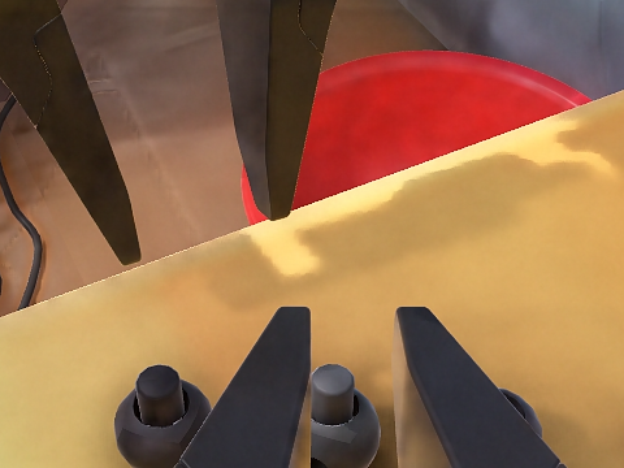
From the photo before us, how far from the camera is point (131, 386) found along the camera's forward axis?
0.621 feet

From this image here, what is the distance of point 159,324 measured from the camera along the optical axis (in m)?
0.20

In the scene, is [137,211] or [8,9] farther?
[137,211]

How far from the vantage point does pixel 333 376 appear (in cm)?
16.3

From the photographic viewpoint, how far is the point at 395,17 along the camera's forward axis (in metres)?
1.16

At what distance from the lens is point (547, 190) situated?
231 mm

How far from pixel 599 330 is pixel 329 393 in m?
0.07

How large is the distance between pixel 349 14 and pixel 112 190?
3.354 ft

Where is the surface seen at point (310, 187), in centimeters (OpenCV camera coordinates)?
(-0.2, -4.3, 89.8)

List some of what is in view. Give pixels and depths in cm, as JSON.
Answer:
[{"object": "small black cylinder", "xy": [168, 402], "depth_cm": 16.1}]

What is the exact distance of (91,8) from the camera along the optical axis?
1.16m

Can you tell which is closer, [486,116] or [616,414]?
[616,414]

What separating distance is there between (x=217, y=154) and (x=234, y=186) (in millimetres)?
52

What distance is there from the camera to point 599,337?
20.0 cm

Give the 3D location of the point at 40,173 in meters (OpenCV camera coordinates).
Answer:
(-0.271, -0.061, 0.958)

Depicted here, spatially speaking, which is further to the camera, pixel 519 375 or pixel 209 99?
pixel 209 99

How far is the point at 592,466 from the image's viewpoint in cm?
17.9

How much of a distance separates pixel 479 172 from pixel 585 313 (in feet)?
0.15
